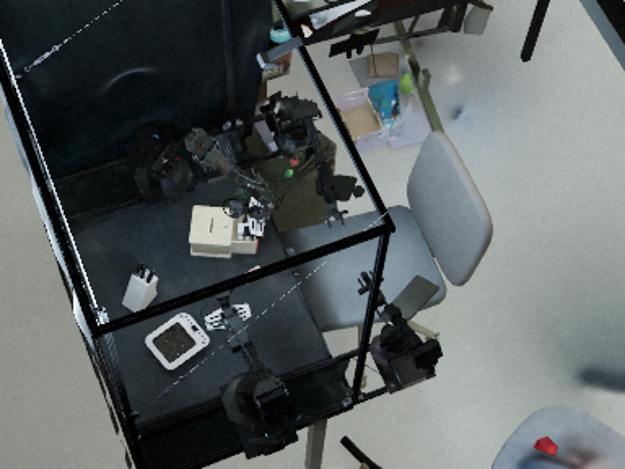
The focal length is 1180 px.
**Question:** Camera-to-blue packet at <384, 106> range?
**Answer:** about 5.43 metres

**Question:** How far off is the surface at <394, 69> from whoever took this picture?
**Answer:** about 5.56 metres

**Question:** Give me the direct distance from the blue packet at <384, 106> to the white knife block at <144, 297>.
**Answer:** about 1.79 metres

